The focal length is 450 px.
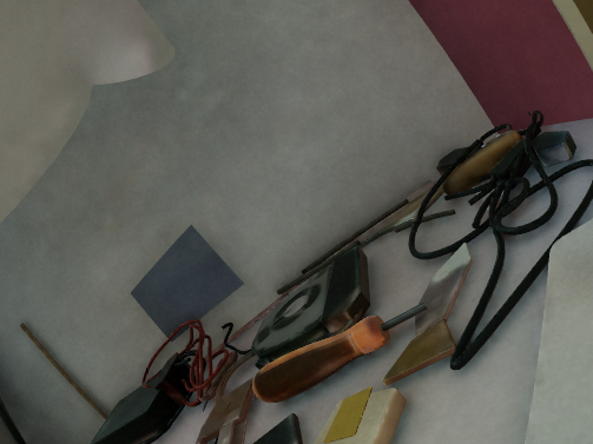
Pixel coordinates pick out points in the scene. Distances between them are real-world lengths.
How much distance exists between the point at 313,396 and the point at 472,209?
0.170 m

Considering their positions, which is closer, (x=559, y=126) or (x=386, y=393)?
(x=386, y=393)

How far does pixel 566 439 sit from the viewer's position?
0.082 m

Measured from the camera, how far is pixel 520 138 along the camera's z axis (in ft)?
1.046

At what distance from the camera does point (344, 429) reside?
0.557 ft

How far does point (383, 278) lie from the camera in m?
0.305

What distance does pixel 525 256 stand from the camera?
203 millimetres

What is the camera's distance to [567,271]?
0.134m

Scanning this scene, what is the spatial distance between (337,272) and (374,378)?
13.3 centimetres

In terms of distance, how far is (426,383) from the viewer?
17.5 centimetres

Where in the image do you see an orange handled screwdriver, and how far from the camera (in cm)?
(287, 373), 23.5 cm

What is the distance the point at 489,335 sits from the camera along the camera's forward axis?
0.168 m

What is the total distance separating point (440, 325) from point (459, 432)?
2.55 inches

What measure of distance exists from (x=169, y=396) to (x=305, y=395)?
0.184 meters

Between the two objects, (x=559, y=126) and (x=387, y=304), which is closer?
(x=387, y=304)

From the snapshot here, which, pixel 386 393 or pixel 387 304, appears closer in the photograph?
pixel 386 393

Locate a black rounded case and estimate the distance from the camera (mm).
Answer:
(163,409), 354 mm

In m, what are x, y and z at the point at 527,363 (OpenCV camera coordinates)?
(0.083, 0.050, 0.142)

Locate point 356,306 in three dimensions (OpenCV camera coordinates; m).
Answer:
(0.036, 0.051, 0.269)
